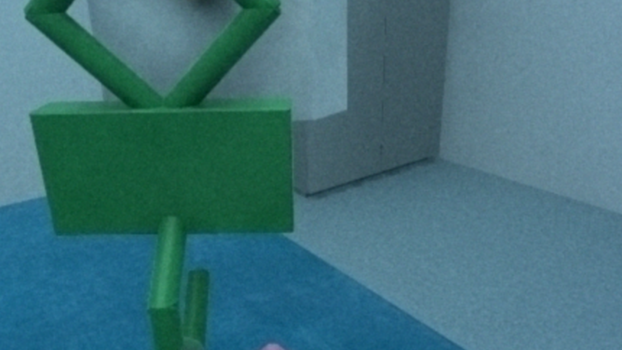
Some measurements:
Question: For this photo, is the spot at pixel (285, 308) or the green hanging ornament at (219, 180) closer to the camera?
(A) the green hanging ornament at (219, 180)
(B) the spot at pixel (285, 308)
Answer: A

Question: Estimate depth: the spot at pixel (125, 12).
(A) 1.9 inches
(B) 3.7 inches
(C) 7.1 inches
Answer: B

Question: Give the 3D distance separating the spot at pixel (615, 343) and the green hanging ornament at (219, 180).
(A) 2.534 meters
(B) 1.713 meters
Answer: B

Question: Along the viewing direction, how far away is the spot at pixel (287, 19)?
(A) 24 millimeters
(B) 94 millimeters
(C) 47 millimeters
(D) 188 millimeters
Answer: B

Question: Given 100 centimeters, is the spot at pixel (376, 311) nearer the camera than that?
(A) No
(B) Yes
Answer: B

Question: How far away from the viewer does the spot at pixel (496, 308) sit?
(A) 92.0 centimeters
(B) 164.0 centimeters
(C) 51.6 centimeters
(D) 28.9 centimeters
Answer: B

